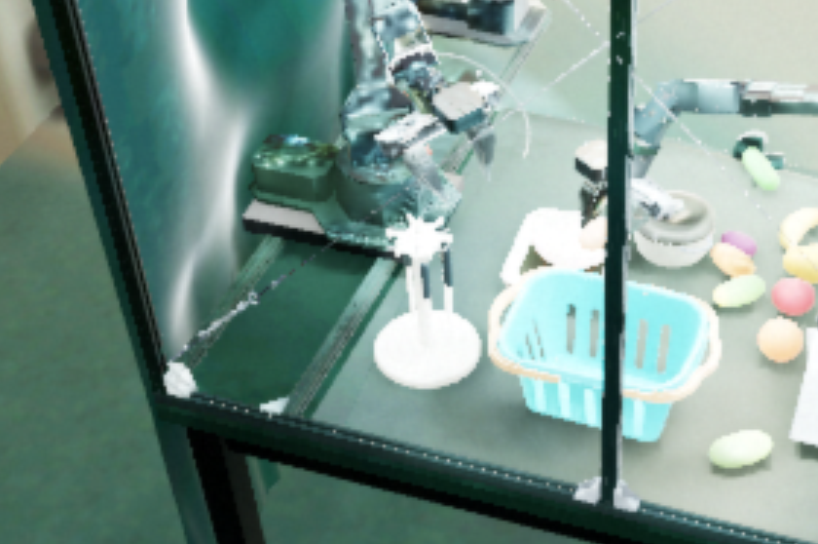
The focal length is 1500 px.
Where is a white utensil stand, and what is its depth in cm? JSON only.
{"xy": [419, 355], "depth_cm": 198.7}
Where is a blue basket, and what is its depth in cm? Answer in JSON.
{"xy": [556, 285], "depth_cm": 193.0}
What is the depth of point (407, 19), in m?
1.713
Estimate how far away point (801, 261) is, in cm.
206.0
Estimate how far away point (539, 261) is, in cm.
207.9
